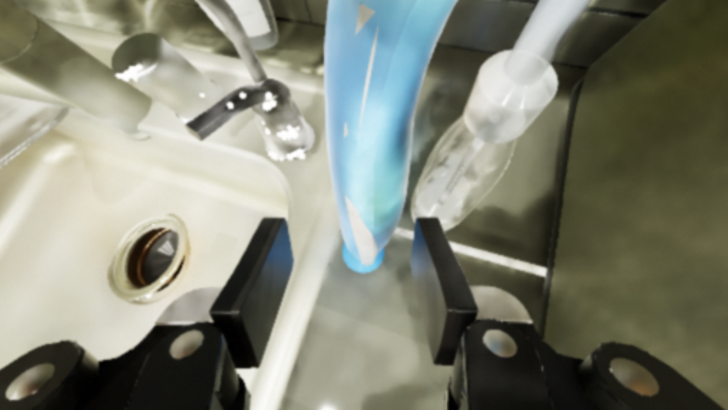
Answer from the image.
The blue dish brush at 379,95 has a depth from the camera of 0.035 m.
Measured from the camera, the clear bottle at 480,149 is 0.095 m away.
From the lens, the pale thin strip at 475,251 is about 0.190 m away.
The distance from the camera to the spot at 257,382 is 0.179 m.
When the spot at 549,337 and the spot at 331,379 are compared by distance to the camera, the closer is the spot at 549,337.
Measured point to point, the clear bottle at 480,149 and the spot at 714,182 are 0.083 m apart.
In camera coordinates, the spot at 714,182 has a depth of 0.093 m.
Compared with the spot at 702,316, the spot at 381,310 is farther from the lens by 0.106 m.
